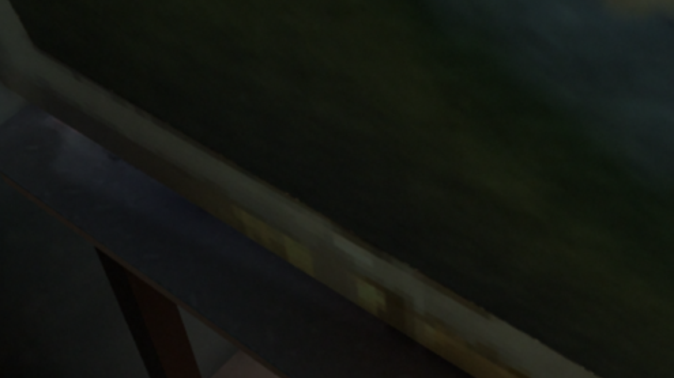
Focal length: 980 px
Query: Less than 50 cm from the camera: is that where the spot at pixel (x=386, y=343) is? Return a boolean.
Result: False
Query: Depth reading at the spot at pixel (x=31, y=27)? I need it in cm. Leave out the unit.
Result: 89.9
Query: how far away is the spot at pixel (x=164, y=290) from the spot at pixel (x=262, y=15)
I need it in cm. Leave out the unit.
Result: 39.7
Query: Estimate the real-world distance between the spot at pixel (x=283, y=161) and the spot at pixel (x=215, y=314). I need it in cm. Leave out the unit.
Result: 19.7
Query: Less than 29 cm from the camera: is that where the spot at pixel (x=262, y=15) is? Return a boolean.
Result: False
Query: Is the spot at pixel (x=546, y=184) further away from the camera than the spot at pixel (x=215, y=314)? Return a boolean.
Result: False
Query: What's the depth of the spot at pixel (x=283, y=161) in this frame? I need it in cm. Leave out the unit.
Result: 76.4
